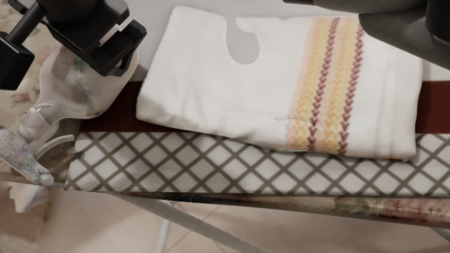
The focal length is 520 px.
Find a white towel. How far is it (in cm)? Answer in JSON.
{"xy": [261, 102], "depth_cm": 62.8}
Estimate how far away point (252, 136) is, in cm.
60.2
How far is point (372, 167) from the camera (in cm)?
59.0
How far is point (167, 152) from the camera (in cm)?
61.5
